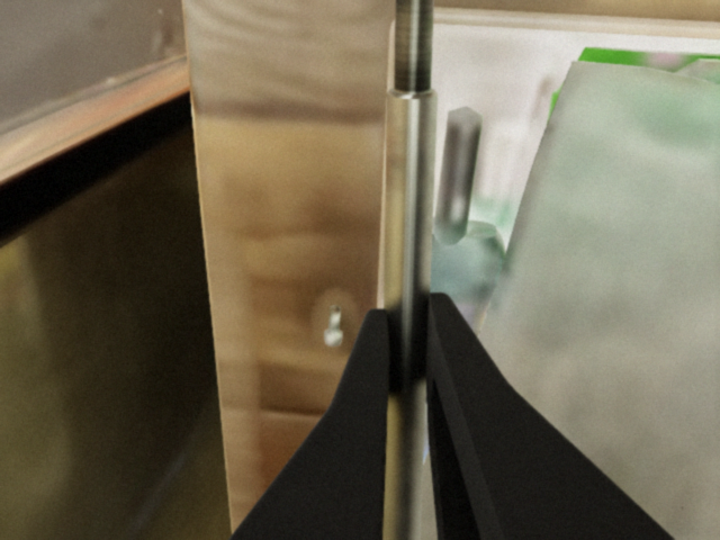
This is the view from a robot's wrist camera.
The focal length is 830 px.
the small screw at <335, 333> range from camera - 226 millimetres
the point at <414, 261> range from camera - 138 millimetres
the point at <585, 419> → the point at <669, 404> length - 17 millimetres
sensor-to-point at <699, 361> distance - 170 millimetres
